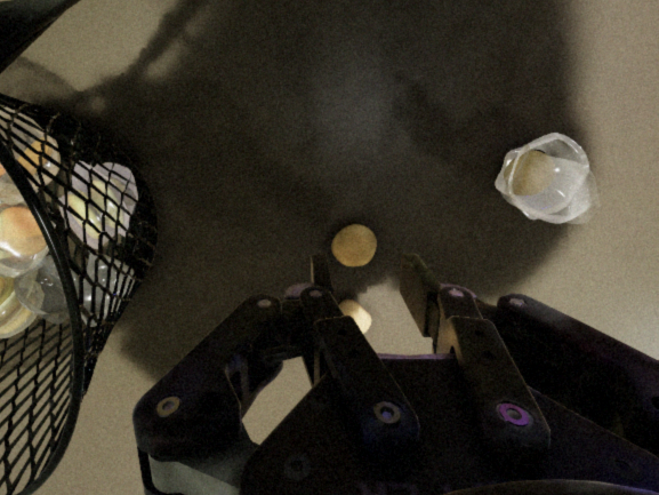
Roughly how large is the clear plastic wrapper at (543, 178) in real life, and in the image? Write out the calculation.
Real size ≈ 4.1 cm
Opposite edges: (531, 141), (559, 222)
Size in pixels = sqrt((559 - 531)^2 + (222 - 141)^2) = 86 px
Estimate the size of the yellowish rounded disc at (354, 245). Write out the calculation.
Real size ≈ 2.5 cm
Opposite edges: (331, 245), (376, 245)
Size in pixels = 376 - 331 = 45 px
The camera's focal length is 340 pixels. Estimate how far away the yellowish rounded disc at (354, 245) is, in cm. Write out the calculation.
Distance from the camera = focal length * real size / size in pixels = 340 * 2.5 / 45 = 18.9 cm
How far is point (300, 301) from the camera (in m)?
0.12
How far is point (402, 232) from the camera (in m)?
0.19
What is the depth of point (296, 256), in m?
0.20
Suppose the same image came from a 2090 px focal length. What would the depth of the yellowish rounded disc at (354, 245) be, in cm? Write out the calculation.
Distance from the camera = focal length * real size / size in pixels = 2090 * 2.5 / 45 = 116.1 cm
